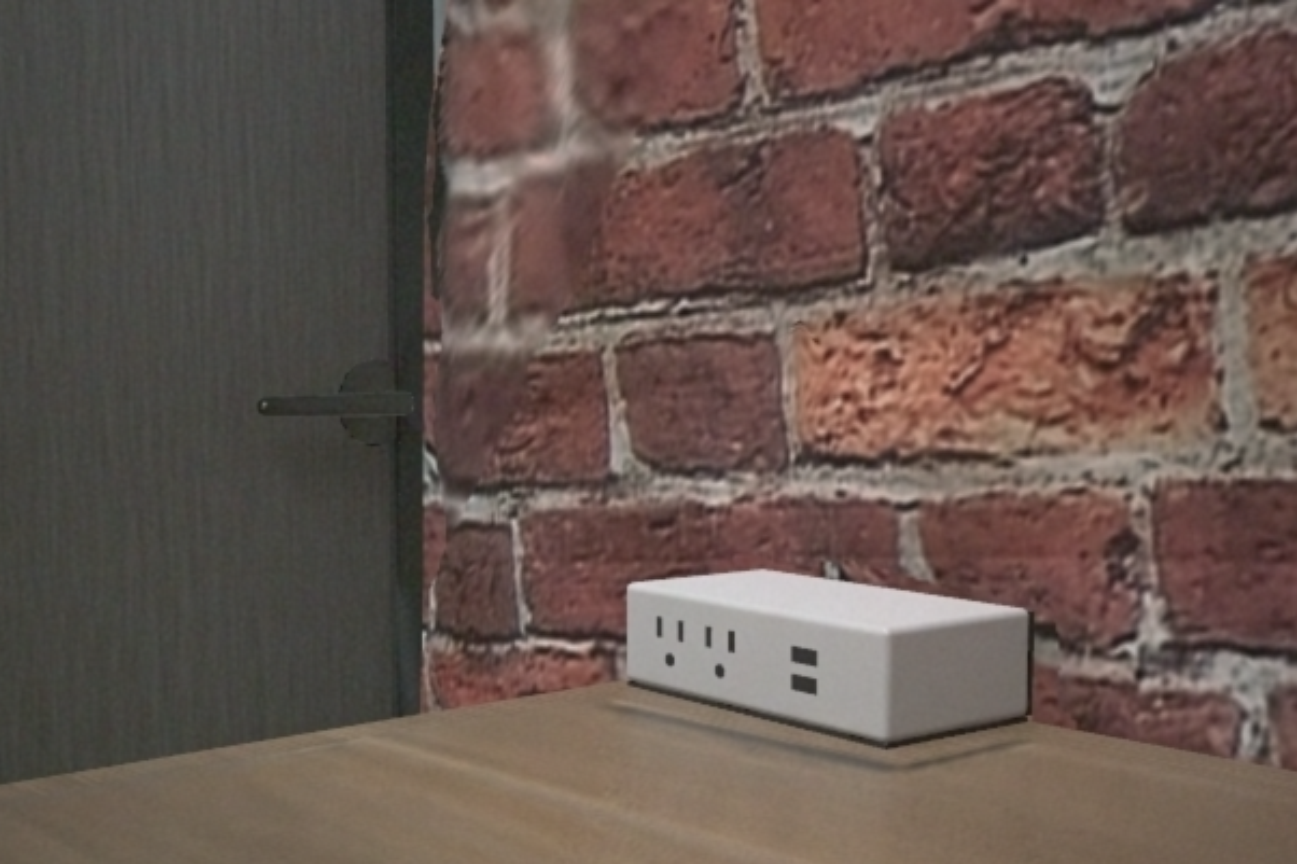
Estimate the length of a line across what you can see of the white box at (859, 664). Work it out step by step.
Physical span ≈ 15.6 cm
Endpoints: (627, 629), (1031, 690)
Span in pixels = sqrt((1031 - 627)^2 + (690 - 629)^2) = 409 px
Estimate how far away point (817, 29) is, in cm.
69.6
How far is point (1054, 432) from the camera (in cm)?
66.2
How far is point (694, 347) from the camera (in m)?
0.752
